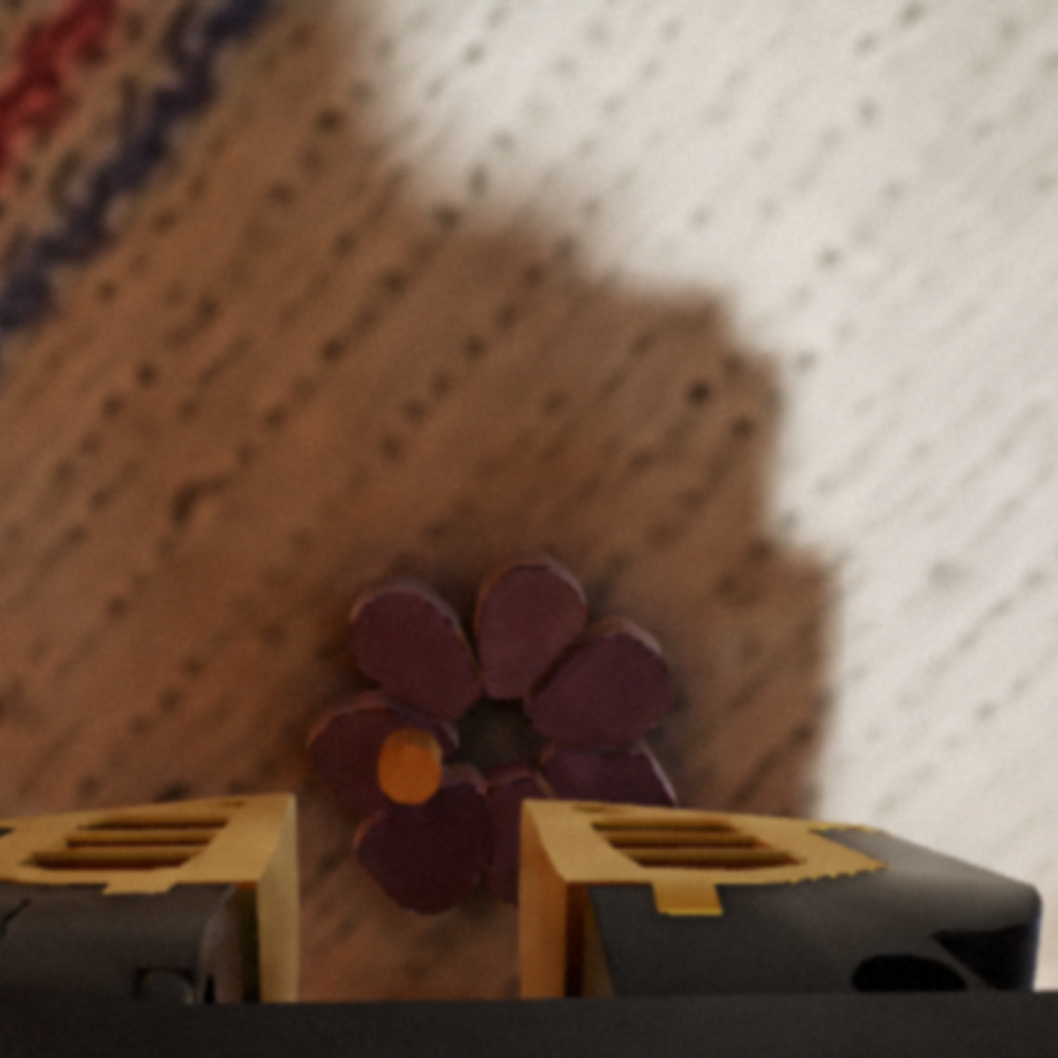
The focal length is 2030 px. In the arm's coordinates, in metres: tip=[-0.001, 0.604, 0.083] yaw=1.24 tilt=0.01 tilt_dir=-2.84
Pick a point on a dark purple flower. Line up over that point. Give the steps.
Dark purple flower: at (443, 845)
Going straight down, the gripper lands at: (408, 786)
Offset right in the picture ≈ 0.003 m
Offset up in the picture ≈ -0.006 m
Picture right, in the arm's axes = (cos(yaw), sin(yaw)) = (cos(1.24), sin(1.24)) = (0.325, 0.946)
Picture up, in the arm's axes = (-sin(yaw), cos(yaw)) = (-0.946, 0.325)
Move = offset right * picture right + offset up * picture up = 0.003 * (0.325, 0.946) + (-0.006) * (-0.946, 0.325) = (0.007, 0.001) m
New position = tip + move = (-0.001, 0.604) + (0.007, 0.001) = (0.006, 0.605) m
Length of the move = sqrt(0.007^2 + 0.001^2) = 0.007 m
Lined up before moving (within 0.02 m)? 0.007 < 0.02, so yes
